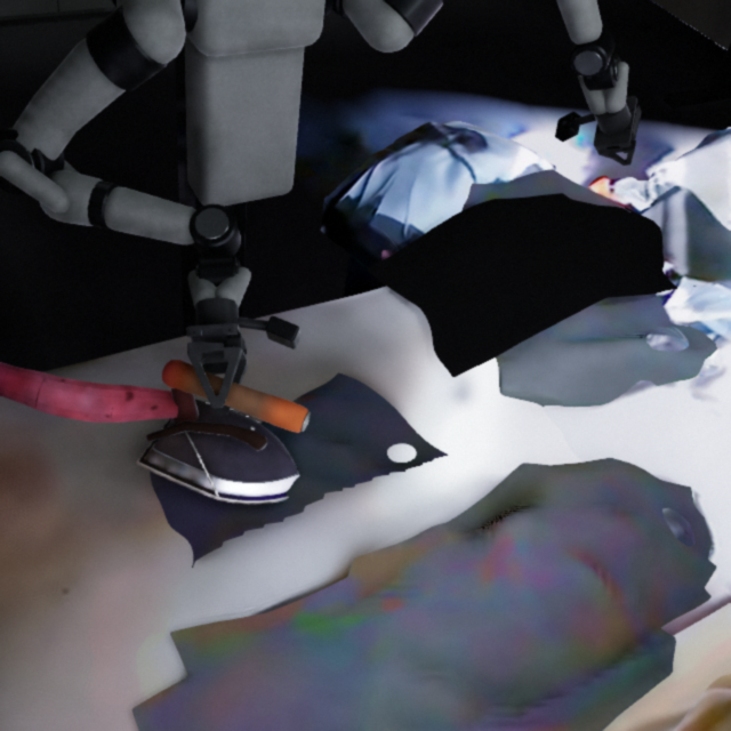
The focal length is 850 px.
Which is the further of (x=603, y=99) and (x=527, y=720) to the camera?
(x=603, y=99)

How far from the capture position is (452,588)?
1.071 metres

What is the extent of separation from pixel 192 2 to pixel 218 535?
0.710 m

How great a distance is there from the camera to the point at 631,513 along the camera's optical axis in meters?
1.184

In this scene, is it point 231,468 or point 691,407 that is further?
point 691,407

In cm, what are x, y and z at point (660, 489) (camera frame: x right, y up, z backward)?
(43.1, -18.1, -124.5)

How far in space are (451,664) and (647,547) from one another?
0.338 metres

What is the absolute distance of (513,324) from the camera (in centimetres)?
142.2

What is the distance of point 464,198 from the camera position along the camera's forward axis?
1696 mm

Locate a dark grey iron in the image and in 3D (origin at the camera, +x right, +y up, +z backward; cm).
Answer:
(230,470), at (-17.8, -13.8, -112.5)

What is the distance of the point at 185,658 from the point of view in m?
0.996

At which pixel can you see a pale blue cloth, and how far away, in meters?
(427,175), 1.700 meters

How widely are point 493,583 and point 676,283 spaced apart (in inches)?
31.96

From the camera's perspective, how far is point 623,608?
1.089 meters

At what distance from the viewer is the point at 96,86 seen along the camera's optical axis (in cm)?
109.3

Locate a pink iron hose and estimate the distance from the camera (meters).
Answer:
(86, 394), 1.092 meters

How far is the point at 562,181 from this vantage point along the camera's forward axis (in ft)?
5.890

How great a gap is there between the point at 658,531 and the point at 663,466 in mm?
151

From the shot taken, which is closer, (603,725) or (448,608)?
(603,725)

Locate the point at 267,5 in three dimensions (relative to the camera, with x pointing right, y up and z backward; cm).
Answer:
(-13.5, 49.8, -118.1)
